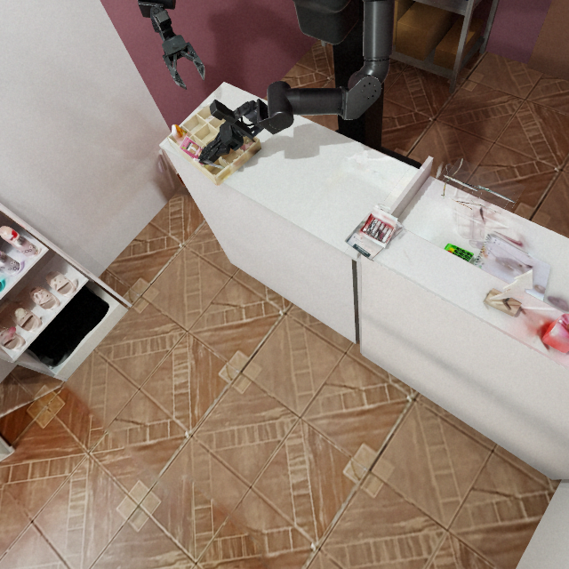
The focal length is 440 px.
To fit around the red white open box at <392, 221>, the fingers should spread 0.09 m.
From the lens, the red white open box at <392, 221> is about 1.24 m away.
